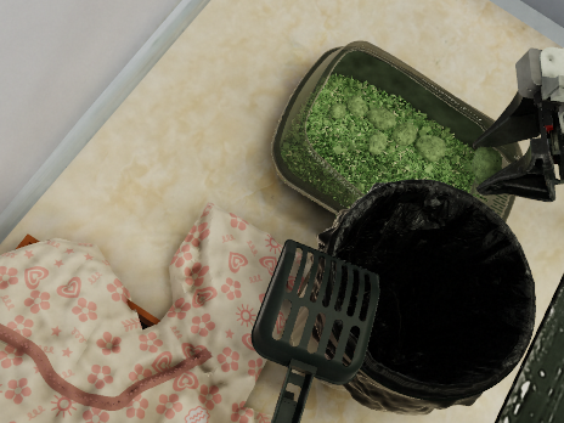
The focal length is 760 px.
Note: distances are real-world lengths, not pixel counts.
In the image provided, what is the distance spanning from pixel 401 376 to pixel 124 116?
578 mm

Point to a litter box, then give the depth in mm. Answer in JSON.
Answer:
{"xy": [315, 174], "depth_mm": 1051}

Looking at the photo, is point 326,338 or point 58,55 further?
point 58,55

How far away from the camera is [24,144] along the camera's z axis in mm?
958

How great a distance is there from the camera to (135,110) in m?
1.121

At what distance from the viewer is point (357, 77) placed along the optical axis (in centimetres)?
121.1

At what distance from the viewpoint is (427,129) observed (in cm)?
120.6

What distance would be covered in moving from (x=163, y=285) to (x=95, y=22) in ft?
1.171

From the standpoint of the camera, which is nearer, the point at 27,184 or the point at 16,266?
the point at 16,266

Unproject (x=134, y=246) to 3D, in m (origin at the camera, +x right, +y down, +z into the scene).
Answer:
(-0.206, 0.048, 1.046)

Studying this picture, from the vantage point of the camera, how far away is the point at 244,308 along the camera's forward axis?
0.994 meters

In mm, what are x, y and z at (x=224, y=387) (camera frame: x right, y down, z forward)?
(-74, 224, 959)

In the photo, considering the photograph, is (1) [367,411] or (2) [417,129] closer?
(1) [367,411]

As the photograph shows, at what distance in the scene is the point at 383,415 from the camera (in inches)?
41.05

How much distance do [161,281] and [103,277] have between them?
0.111 m

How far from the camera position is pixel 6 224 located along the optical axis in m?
1.026

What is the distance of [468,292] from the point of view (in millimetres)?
928

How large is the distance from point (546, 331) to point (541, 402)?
4.26 inches
